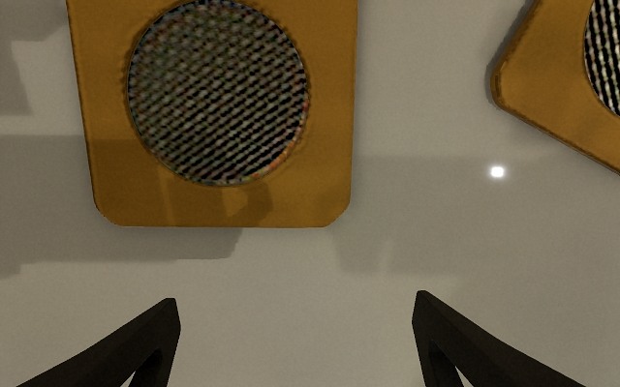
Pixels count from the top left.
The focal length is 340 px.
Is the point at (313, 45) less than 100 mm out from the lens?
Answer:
no
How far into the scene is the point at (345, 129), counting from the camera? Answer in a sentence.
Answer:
The depth is 185 mm.
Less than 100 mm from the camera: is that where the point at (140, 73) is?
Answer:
no
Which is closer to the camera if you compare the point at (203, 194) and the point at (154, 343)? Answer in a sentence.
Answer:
The point at (154, 343) is closest.
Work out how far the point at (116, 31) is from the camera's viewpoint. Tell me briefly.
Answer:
Close to 173 mm.
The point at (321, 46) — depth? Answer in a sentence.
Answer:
The point at (321, 46) sits about 175 mm away.
